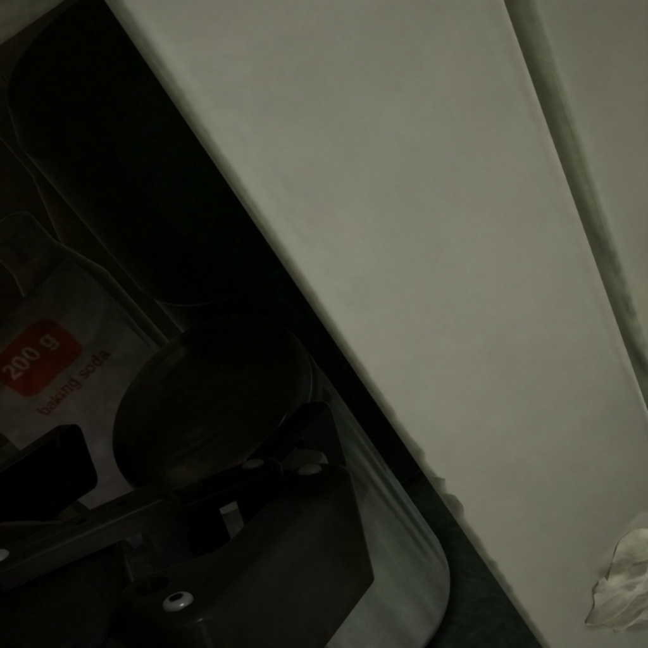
### I need to know: is the point at (607, 521) nearer the camera than the point at (231, 276) is?
Yes.

### I need to know: is the point at (579, 501) nearer the camera than the point at (382, 207) is?
No.

### I need to know: is the point at (133, 355) nearer the camera than the point at (131, 52) is?
No.

### What depth would a depth sensor at the camera report for the point at (631, 630)? A rough figure will do. Answer in a sentence.
The point at (631, 630) appears at a camera distance of 25 cm.

### What distance is there between the point at (131, 52) and the point at (382, 207)? A rough figure will do. Answer in a sentence.
The point at (382, 207) lies at a distance from the point at (131, 52) of about 16 cm.

### How long would a straight line from the point at (231, 276) to the point at (133, 355) be? A rough figure will do. Answer in a sentence.
The straight-line distance between the point at (231, 276) and the point at (133, 355) is 9 cm.

